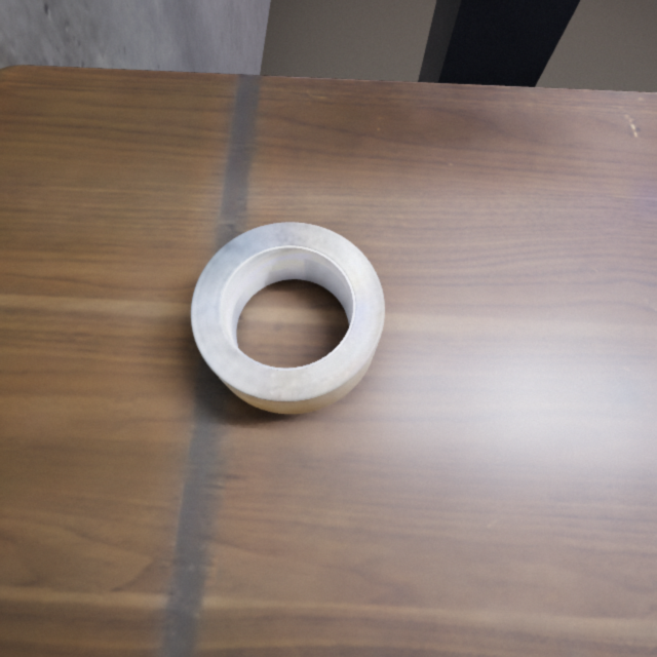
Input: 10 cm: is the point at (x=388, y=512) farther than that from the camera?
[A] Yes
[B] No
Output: [A]
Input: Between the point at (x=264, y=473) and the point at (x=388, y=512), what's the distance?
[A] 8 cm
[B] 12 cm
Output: [A]
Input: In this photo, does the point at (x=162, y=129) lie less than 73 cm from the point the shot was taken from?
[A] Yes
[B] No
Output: [A]
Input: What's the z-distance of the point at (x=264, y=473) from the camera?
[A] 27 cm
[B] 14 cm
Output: [A]
